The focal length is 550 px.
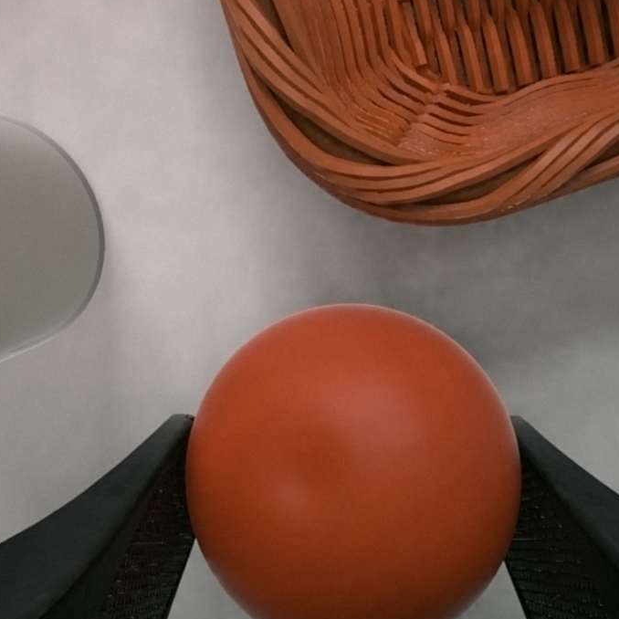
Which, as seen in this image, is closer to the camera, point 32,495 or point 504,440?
point 504,440

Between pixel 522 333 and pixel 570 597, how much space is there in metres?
0.086

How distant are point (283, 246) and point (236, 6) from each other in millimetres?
80

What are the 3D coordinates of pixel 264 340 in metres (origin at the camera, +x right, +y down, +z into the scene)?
(-0.009, 0.006, 0.105)

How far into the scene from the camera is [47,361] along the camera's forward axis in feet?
0.544

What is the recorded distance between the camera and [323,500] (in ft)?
0.288

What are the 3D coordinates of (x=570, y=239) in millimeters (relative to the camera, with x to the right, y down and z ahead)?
(73, -20, 152)

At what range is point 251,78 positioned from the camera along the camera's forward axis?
85 mm

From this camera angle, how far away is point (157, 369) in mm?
165

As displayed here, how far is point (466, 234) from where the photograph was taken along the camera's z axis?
153 millimetres

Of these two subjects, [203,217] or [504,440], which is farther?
[203,217]

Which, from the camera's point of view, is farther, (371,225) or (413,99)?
(371,225)

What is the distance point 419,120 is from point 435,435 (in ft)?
0.237

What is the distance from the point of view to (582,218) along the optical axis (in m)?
0.151

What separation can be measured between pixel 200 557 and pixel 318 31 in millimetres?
155

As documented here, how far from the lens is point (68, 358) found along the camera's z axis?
0.542 ft

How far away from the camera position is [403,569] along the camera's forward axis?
8.5 centimetres
